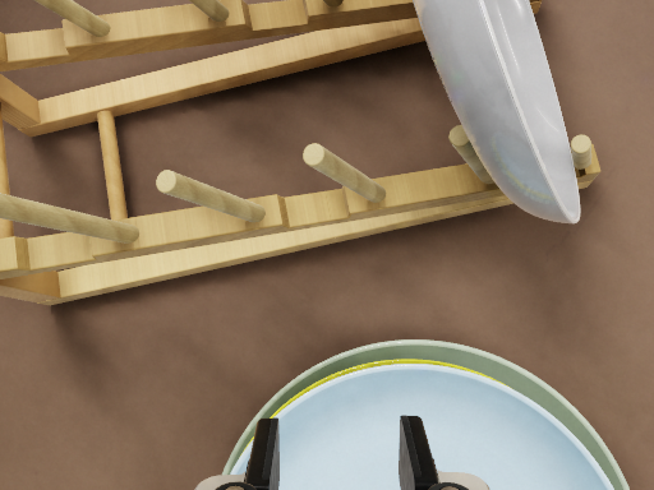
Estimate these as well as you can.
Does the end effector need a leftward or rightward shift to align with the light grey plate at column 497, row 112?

Right

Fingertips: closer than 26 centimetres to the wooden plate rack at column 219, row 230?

Yep

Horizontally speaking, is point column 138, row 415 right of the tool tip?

Nope

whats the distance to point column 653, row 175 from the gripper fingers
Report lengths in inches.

9.5 inches

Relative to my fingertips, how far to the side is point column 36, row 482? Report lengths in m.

Left: 0.159 metres

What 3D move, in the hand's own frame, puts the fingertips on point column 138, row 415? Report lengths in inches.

Left: 4.1 inches, then down: 2.7 inches, then forward: 5.9 inches

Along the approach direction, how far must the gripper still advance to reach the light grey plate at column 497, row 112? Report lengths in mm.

25 millimetres

